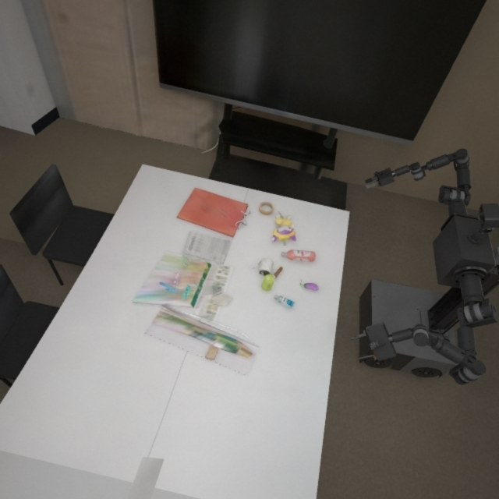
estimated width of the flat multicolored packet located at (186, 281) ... 1.0 ft
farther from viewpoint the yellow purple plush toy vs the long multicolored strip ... the yellow purple plush toy
